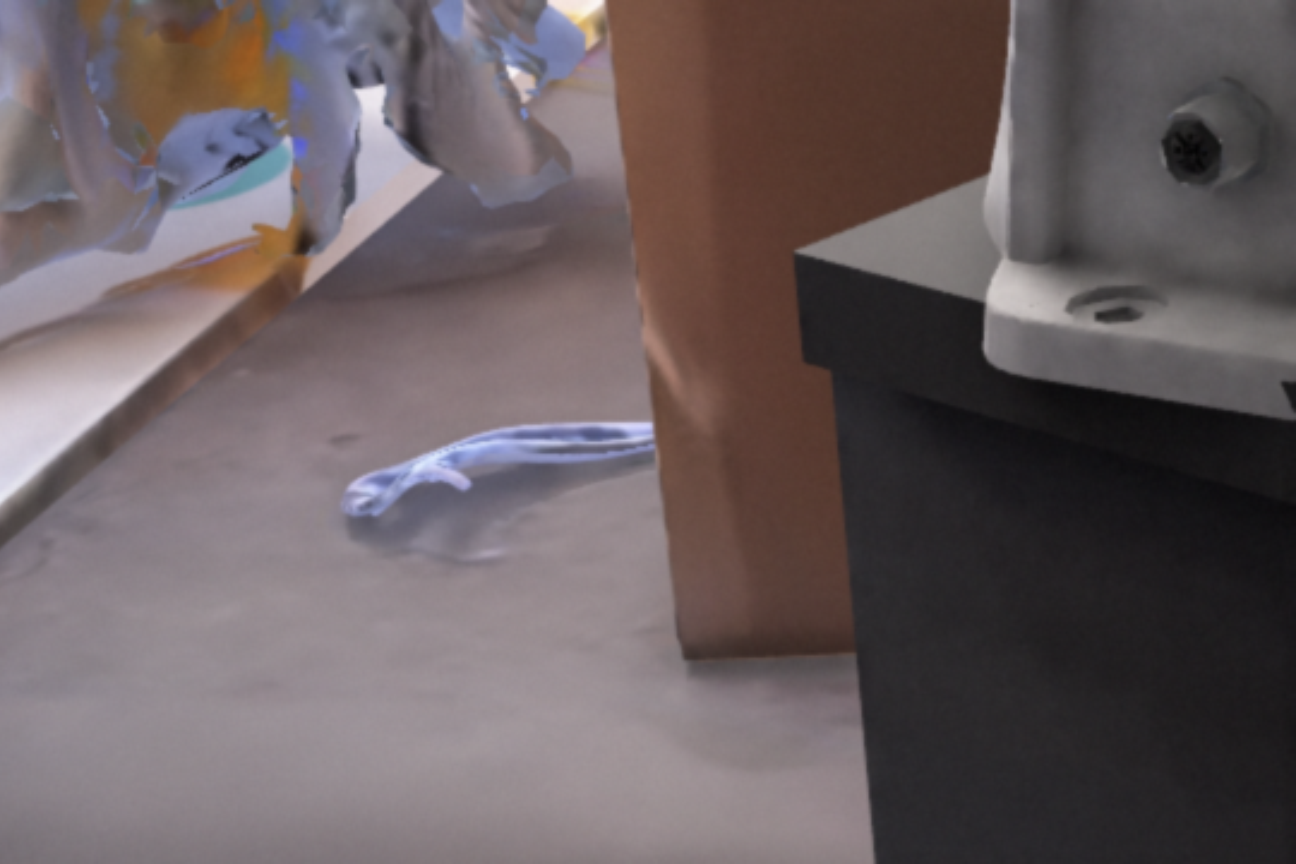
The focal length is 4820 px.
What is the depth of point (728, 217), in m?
1.163
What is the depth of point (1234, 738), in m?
0.808
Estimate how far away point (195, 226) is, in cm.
155.5
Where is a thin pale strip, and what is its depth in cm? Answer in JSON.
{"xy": [440, 462], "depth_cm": 131.3}
